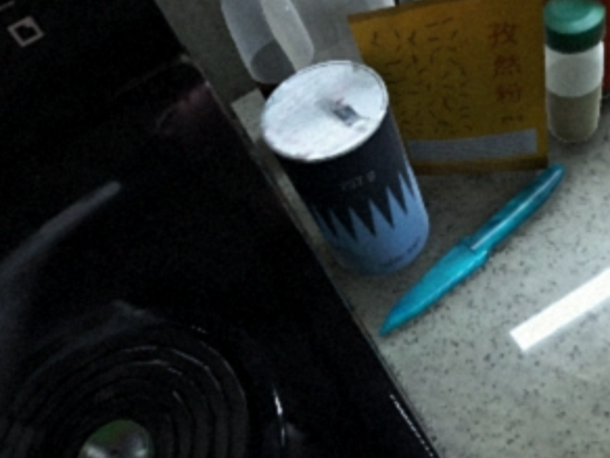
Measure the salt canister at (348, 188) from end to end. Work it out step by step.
Real size ≈ 15.7 cm
Opposite edges: (309, 67), (377, 275)
Size in the image = sqrt((377 - 309)^2 + (275 - 67)^2) = 219 px
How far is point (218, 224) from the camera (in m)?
0.49
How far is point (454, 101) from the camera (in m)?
0.45
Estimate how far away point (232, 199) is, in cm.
49.2
